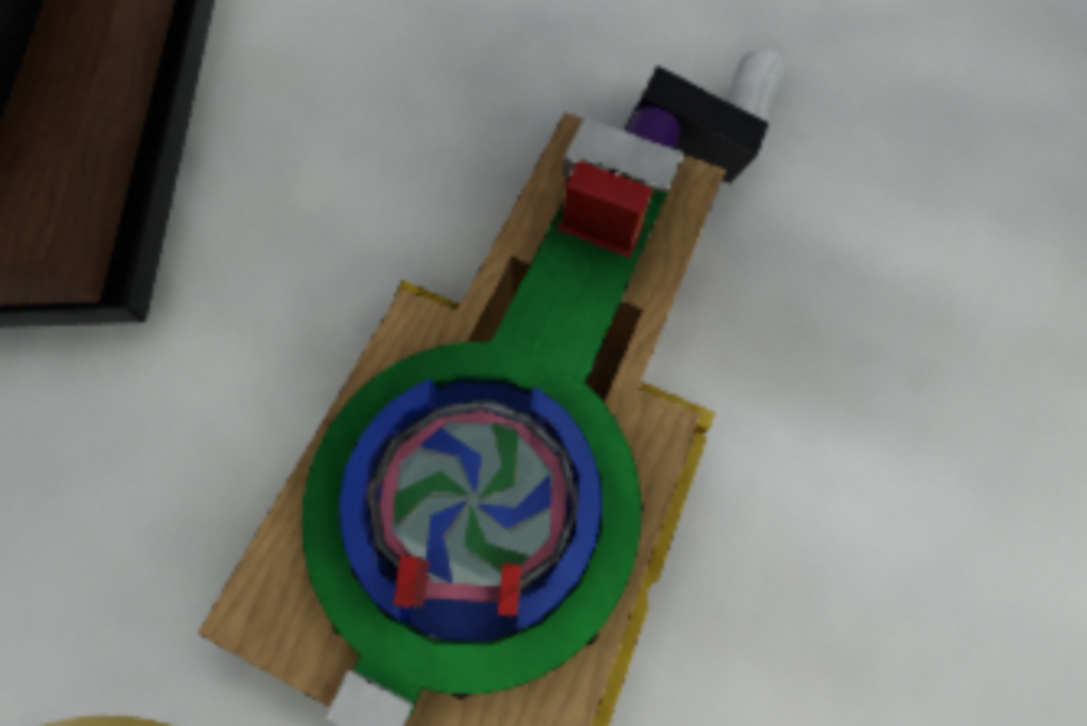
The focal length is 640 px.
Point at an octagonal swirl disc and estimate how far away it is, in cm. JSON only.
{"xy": [480, 516], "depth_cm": 15.8}
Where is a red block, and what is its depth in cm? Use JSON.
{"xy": [593, 190], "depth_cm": 16.9}
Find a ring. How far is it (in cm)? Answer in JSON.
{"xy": [454, 620], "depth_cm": 15.2}
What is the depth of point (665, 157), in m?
0.194
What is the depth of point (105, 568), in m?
0.191
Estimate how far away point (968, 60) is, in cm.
27.3
